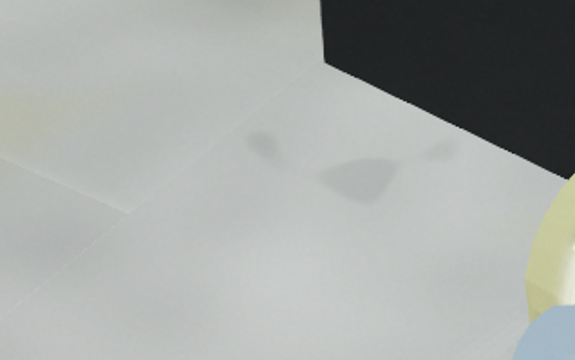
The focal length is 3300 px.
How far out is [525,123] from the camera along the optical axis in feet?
9.822

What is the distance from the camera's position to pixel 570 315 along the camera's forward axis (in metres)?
2.443

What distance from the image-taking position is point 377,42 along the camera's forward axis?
3.088m

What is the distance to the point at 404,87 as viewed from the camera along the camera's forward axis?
3092mm

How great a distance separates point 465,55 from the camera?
3.005 m

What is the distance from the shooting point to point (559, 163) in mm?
2987

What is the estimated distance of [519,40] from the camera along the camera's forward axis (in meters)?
2.942

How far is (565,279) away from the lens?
8.673 ft

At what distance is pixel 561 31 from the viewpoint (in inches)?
114.01
